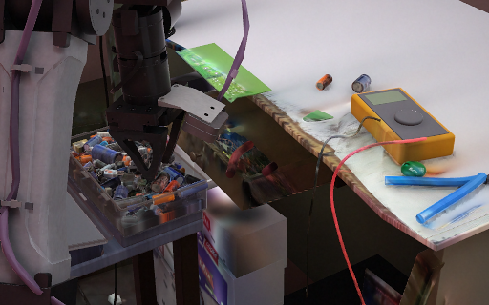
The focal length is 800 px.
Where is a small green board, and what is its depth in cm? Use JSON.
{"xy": [309, 117], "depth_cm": 99.9}
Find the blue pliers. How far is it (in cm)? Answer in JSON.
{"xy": [481, 178], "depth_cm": 85.8}
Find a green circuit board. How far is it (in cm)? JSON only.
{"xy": [215, 60], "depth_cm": 115.0}
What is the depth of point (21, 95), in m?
0.612
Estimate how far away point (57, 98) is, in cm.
61.7
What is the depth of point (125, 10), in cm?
87.3
